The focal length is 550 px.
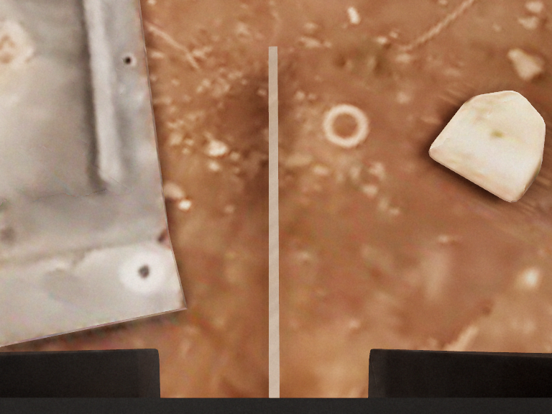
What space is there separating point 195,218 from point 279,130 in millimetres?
44

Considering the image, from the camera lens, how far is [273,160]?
0.177 meters

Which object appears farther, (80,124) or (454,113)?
(454,113)

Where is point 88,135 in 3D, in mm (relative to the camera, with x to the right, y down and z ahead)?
(-61, -23, 181)

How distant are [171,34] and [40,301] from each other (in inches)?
4.30

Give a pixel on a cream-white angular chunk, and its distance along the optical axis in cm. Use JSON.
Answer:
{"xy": [489, 138], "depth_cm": 18.8}

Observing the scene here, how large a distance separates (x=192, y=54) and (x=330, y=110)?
5.7 cm

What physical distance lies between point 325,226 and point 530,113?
8.1cm

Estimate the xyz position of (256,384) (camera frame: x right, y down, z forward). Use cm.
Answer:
(-0.6, 5.7, 17.7)

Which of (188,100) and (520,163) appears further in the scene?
(188,100)

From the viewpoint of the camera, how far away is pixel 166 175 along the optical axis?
19.7 centimetres

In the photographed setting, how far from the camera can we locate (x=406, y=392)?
3.11 inches

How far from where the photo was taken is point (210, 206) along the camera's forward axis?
0.636 feet

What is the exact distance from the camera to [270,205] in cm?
17.3

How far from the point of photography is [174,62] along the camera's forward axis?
210mm

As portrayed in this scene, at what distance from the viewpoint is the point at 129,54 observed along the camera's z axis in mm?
204

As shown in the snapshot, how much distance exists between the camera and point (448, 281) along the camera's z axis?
0.186 meters
